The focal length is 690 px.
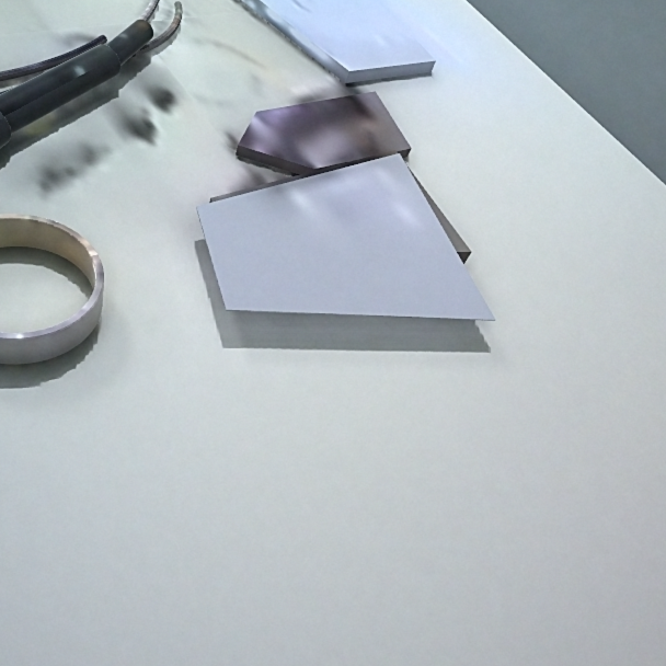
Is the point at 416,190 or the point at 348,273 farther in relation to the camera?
the point at 416,190

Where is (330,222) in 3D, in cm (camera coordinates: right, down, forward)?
(-0.2, -7.2, 45.2)

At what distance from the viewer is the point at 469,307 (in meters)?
0.444

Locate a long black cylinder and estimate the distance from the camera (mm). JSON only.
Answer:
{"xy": [35, 96], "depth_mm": 435}

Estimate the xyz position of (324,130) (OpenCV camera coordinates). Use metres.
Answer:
(-0.006, -0.154, 0.529)

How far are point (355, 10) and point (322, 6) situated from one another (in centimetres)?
3.4

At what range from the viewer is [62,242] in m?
0.389

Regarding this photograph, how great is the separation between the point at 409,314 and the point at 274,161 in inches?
6.29

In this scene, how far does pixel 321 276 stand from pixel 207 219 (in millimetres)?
77

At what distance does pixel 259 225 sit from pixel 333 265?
53 millimetres

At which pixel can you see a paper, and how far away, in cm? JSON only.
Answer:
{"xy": [382, 218], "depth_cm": 47.0}

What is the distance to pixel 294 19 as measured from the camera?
60.8 centimetres

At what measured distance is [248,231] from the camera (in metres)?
0.425

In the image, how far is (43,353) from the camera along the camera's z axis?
0.350 meters

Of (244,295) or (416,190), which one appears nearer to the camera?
(244,295)

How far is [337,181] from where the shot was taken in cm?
47.9

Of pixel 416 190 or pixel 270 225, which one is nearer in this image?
pixel 270 225

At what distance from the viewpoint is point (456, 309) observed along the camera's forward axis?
17.27 inches

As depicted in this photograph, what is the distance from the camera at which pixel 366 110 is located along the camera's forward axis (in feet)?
1.845
